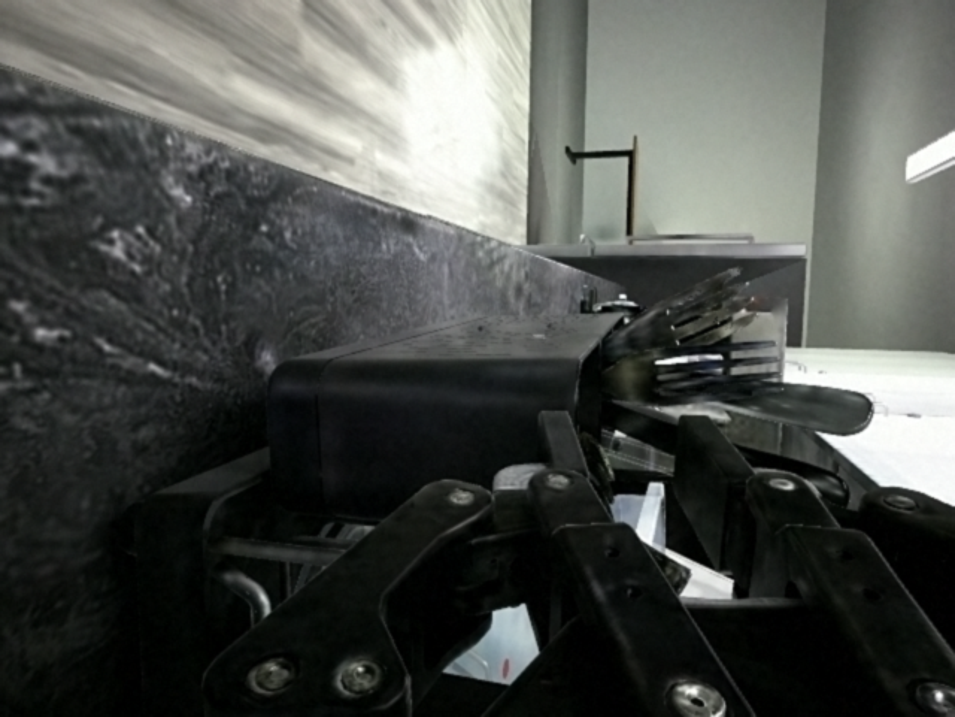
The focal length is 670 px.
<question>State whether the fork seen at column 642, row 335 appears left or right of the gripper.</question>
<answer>right</answer>
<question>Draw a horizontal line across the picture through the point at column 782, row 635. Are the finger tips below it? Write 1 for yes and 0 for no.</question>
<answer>0</answer>
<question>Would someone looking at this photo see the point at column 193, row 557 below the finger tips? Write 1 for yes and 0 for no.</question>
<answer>1</answer>
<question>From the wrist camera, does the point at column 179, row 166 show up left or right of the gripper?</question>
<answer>left</answer>
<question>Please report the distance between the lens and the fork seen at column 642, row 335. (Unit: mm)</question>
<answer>286 millimetres</answer>
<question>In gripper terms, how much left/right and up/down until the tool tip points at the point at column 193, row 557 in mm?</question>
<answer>left by 127 millimetres; down by 51 millimetres</answer>
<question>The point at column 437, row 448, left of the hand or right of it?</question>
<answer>left</answer>
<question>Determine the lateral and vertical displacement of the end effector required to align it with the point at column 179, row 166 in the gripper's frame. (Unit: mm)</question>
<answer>left by 153 millimetres; up by 68 millimetres</answer>
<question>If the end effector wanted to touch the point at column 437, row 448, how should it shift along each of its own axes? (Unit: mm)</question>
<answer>left by 50 millimetres; down by 19 millimetres; forward by 42 millimetres</answer>
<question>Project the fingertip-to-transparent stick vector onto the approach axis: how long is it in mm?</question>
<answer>115 millimetres</answer>
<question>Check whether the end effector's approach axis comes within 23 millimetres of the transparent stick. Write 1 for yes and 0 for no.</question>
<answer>0</answer>
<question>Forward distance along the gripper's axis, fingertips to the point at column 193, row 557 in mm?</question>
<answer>29 millimetres</answer>
